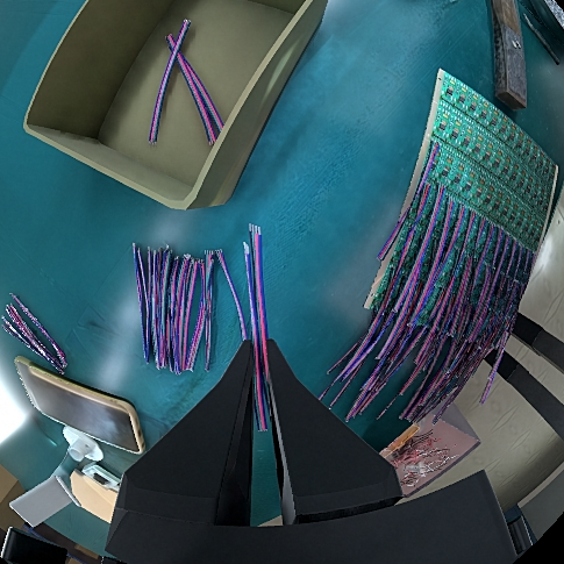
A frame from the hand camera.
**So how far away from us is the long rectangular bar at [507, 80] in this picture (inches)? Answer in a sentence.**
From where the picture was taken, the long rectangular bar at [507, 80] is about 4.7 inches away.

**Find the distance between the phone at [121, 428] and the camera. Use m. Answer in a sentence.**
The distance between the lens and the phone at [121, 428] is 0.225 meters.

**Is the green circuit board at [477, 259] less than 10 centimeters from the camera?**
nope

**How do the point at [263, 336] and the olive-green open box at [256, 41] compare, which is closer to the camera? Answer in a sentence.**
Comparing how far the point at [263, 336] and the olive-green open box at [256, 41] are from the camera, the nearer is the point at [263, 336].

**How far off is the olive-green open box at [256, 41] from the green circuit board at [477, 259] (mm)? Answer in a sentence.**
Measured point to point, the green circuit board at [477, 259] and the olive-green open box at [256, 41] are 232 millimeters apart.

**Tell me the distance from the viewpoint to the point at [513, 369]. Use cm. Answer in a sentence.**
Along the camera's viewing axis, the point at [513, 369] is 43.4 centimeters out.

